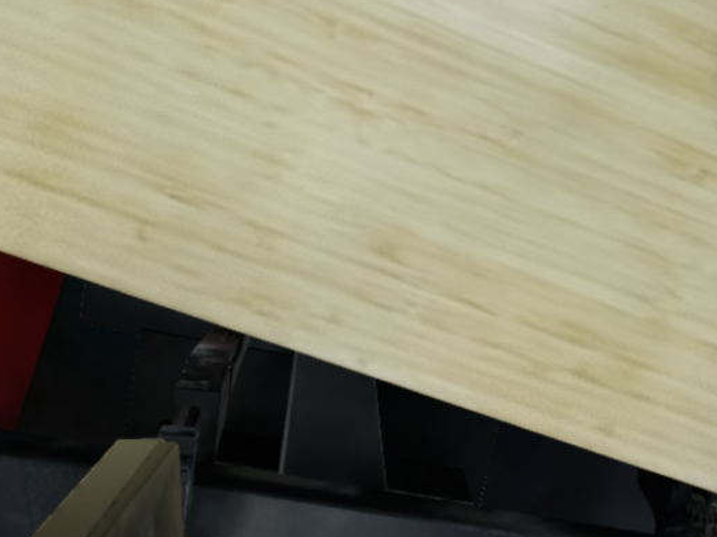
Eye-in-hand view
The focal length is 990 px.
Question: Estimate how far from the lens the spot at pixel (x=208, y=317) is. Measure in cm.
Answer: 40.9 centimetres.

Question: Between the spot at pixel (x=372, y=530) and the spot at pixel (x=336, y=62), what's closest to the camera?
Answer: The spot at pixel (x=336, y=62).

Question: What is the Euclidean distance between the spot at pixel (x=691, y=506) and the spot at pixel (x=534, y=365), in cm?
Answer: 14.8 centimetres.

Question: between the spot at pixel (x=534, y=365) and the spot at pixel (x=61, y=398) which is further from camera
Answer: The spot at pixel (x=61, y=398).

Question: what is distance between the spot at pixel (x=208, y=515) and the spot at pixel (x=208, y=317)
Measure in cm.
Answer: 10.3 centimetres.

